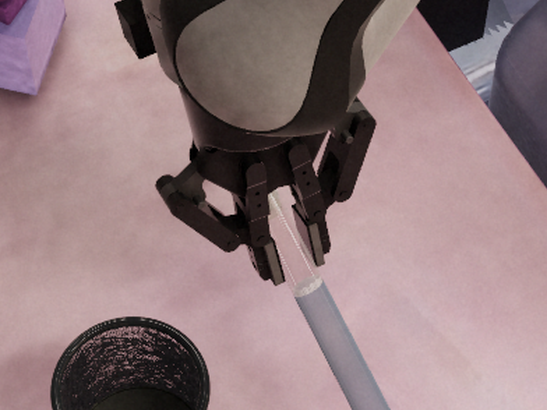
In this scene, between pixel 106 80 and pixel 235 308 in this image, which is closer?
pixel 235 308

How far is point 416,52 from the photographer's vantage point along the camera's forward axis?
135.0 centimetres

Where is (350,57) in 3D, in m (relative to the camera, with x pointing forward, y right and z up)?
(0.872, 0.034, 0.065)

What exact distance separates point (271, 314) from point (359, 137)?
0.561 ft

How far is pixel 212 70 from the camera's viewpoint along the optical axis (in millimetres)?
889

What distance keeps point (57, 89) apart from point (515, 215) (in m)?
0.318

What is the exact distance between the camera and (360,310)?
1.258 m

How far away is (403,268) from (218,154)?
0.218m

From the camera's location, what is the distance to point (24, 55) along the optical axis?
50.75 inches

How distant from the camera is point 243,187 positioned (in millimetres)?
1122

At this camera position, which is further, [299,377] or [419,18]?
[419,18]

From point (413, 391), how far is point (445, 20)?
1.781ft

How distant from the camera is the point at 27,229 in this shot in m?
1.287

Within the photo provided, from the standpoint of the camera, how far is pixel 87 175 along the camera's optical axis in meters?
1.305

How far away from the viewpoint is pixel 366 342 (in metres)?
1.248

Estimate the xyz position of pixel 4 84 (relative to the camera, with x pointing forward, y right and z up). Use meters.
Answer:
(1.330, -0.180, 0.081)

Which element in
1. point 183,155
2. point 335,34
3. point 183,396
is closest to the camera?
point 335,34

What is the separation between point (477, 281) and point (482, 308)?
0.78 inches

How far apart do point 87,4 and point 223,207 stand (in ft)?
0.609

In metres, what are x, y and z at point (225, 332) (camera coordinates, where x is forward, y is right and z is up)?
(1.251, -0.030, -0.081)

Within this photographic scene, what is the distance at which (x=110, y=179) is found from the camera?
1304mm

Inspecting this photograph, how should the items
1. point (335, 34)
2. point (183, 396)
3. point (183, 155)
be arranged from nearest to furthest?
point (335, 34)
point (183, 396)
point (183, 155)
